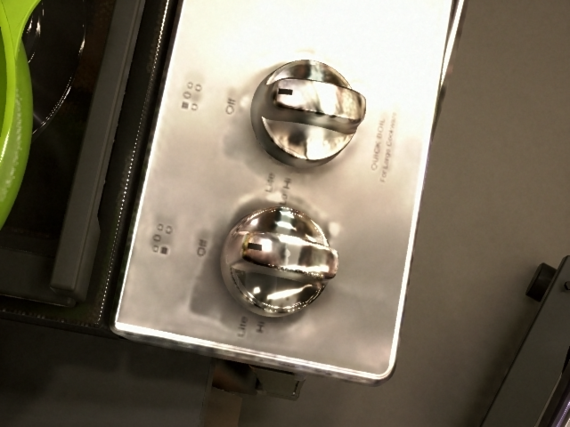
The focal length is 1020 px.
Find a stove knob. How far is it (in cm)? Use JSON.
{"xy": [301, 92], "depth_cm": 45.1}
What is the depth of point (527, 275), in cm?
139.9
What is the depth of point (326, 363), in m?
0.475
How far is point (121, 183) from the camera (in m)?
0.464
